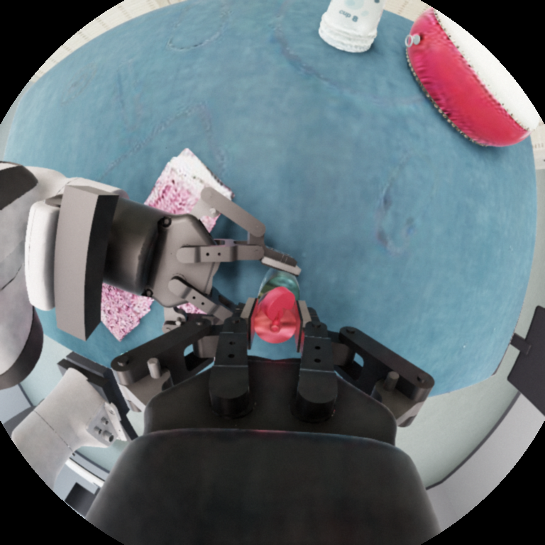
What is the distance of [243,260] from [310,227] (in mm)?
81

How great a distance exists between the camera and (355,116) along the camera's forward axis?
0.614 feet

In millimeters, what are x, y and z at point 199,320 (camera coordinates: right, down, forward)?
(-39, 25, 107)

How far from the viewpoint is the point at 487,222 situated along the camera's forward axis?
0.20 m

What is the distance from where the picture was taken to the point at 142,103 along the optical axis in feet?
0.61

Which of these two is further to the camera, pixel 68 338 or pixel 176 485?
pixel 68 338

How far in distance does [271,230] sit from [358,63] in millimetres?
260

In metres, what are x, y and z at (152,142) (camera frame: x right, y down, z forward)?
(-0.148, -0.160, 0.201)

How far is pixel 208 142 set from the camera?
0.662 feet

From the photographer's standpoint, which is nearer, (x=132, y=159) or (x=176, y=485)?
(x=176, y=485)

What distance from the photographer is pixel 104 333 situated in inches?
10.52

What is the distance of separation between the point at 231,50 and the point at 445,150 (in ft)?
1.03

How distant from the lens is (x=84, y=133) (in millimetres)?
192

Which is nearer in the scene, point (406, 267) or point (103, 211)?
point (103, 211)

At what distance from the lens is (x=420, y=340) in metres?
0.25

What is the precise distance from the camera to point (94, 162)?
0.672ft

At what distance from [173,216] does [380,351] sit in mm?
163
